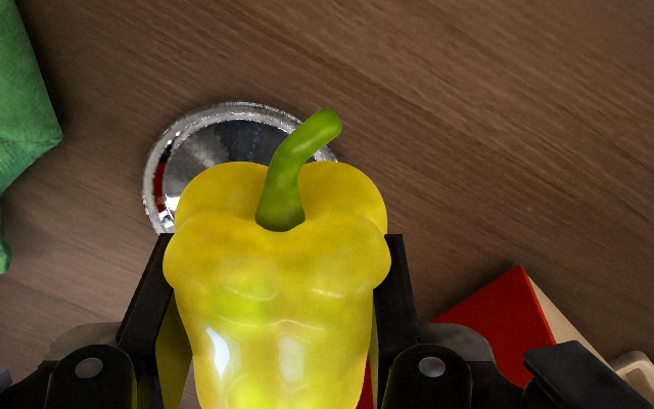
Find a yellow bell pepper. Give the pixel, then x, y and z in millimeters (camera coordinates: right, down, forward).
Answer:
(276, 297), at (-9, 16, 117)

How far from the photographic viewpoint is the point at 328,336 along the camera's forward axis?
0.119m

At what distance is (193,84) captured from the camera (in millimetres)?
293

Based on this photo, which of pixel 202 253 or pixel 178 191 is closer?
pixel 202 253

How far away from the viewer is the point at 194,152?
0.307 m

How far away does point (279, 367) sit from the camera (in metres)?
0.129

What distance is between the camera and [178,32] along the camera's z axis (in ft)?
0.923

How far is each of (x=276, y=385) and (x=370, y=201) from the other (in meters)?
0.042

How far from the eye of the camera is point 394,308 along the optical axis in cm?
11.5

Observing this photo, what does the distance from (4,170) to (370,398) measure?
0.681ft

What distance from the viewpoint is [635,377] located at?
1.173ft

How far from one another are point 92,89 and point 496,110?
0.182 metres

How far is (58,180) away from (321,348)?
0.778 ft

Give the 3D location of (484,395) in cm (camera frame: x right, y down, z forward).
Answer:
(2.4, 2.9, 10.1)

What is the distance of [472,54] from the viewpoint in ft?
0.936

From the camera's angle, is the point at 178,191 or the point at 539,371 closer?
the point at 539,371

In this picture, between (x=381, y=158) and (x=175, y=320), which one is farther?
(x=381, y=158)

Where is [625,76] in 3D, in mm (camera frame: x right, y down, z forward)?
(132, -56, 289)
